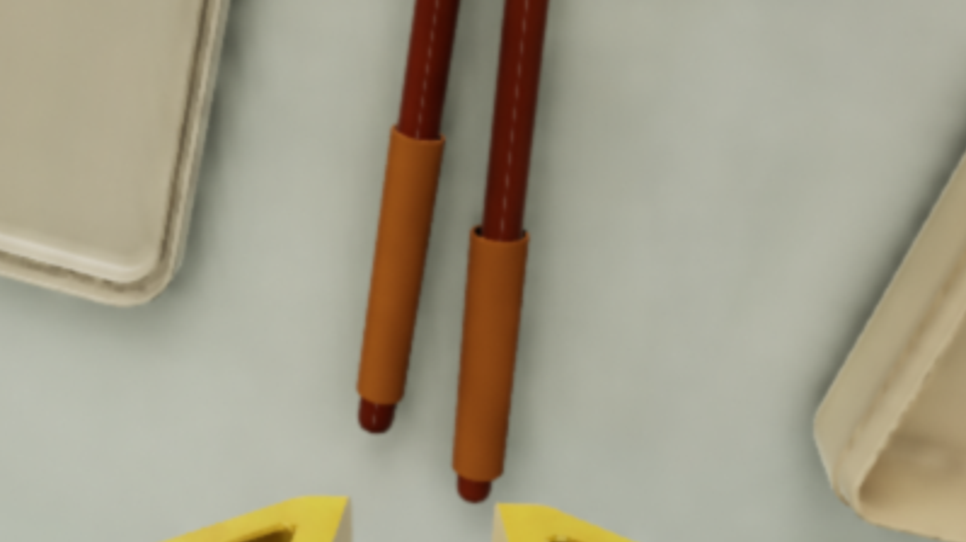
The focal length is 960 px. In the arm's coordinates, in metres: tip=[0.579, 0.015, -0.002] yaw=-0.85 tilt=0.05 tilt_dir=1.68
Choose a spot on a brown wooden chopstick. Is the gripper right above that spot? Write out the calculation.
Brown wooden chopstick: pixel (490, 431)
Where the gripper would land: (446, 196)
Gap right in the picture ≈ 0.010 m
Gap up in the picture ≈ -0.045 m
Picture right, in the arm's axes = (cos(yaw), sin(yaw)) = (cos(-0.85), sin(-0.85)) = (0.660, -0.751)
Picture up, in the arm's axes = (-sin(yaw), cos(yaw)) = (0.751, 0.660)
Move = gap right × picture right + gap up × picture up = 0.010 × (0.660, -0.751) + (-0.045) × (0.751, 0.660) = (-0.027, -0.037) m
Target = tip + move = (0.579, 0.015) + (-0.027, -0.037) = (0.552, -0.022) m
Length of the move = √((-0.027)² + (-0.037)²) = 0.046 m
Lined up (within 0.02 m)? 0.046 ≥ 0.02, so no
